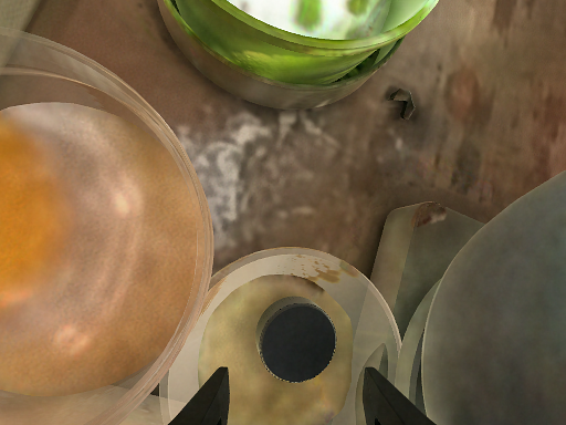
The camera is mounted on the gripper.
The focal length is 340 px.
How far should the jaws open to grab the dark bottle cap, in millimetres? 40 millimeters
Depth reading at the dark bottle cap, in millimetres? 159 millimeters
